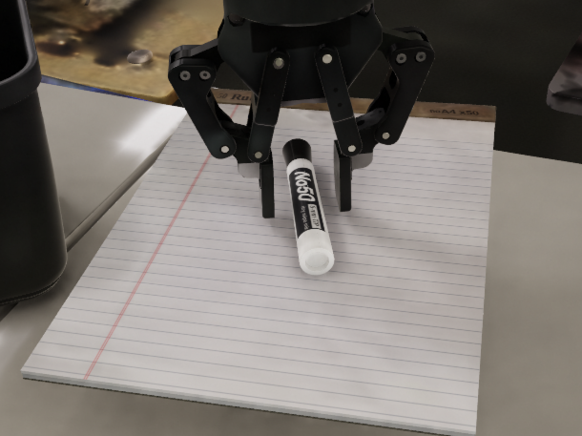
depth of the black-and-white marker at 316,228
Answer in centimeters. A rough figure will do.
Answer: 47
I'd like to know which is nearer the camera: the point at 567,364 or the point at 370,2.
Answer: point at 370,2
Camera-to-point at 483,407 range? Answer in centimeters. A rough figure will do.
Answer: 50
Seen from the camera, which is farther off, the point at 238,191 or the point at 271,105?
Answer: point at 238,191
